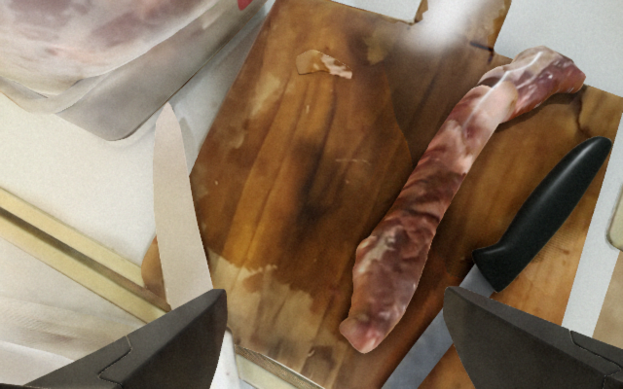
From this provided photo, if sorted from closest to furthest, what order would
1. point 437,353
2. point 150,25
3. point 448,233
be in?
point 150,25 → point 437,353 → point 448,233

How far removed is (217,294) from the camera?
98 millimetres

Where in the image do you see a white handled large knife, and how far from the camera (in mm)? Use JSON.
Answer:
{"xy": [167, 170], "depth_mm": 295}

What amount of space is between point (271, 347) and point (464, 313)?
19.8cm

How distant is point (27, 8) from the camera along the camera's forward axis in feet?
0.531

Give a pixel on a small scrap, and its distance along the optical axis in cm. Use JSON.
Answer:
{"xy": [319, 63], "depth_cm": 30.5}

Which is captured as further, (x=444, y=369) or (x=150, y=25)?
(x=444, y=369)

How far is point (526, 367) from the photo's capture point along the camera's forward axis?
7.2cm

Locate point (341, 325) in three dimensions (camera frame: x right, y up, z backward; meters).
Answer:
(0.021, -0.094, -0.257)

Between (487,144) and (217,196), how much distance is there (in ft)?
0.721

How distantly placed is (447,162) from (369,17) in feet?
0.498

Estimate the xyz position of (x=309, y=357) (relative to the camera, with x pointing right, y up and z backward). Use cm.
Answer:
(-0.2, -11.8, -25.8)

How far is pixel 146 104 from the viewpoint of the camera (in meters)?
0.319

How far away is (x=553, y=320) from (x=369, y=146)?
0.182m

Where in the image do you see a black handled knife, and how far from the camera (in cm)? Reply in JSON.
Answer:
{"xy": [494, 259], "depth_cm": 24.9}

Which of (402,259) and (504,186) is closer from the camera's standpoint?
(402,259)

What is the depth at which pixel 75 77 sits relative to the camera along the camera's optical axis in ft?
0.780

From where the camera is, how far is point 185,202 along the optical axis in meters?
0.286

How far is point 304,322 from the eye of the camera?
263 mm

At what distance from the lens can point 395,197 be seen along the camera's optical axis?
0.913 ft

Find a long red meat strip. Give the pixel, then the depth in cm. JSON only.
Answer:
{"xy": [439, 173], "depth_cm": 26.0}
